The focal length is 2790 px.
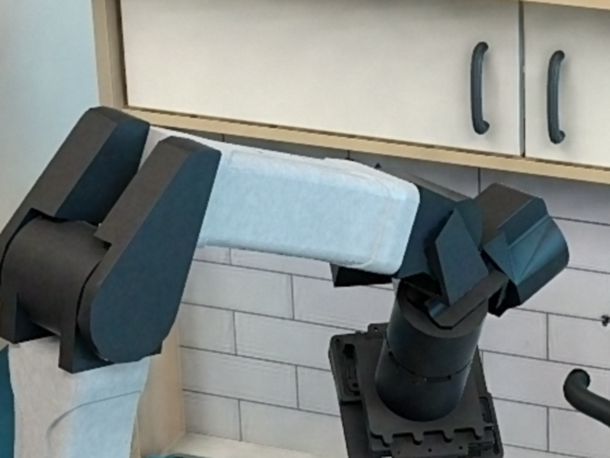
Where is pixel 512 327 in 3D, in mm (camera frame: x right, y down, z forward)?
(147, 70, 1970)

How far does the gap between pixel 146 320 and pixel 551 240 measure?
0.347 metres

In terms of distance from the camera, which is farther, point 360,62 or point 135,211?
point 360,62

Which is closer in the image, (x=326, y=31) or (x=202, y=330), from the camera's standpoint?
(x=326, y=31)

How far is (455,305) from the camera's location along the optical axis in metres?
1.703

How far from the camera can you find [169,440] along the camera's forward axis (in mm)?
2100

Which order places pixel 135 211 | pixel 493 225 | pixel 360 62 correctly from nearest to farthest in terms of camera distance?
1. pixel 135 211
2. pixel 493 225
3. pixel 360 62

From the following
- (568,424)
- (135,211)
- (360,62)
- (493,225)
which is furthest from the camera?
(568,424)

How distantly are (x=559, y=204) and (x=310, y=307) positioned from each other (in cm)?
22.1

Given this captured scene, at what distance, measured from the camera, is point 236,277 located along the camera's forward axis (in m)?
2.048

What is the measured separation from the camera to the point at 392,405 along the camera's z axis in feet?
5.824

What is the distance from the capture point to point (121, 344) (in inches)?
58.52

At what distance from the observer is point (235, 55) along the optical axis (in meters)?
1.897

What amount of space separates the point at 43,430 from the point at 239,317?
556mm

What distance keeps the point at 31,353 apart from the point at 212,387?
591 millimetres

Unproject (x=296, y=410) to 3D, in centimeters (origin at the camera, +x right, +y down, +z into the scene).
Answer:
(-0.7, 13.5, 207.5)

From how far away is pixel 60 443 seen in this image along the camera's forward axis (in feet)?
4.958

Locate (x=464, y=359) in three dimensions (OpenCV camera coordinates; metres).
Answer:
(0.099, 0.081, 1.729)

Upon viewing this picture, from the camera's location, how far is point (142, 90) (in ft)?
6.363

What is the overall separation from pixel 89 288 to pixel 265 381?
0.619 m

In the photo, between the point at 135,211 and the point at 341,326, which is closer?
the point at 135,211

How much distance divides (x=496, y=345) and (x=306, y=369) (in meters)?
0.156

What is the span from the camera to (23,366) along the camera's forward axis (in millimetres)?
1521
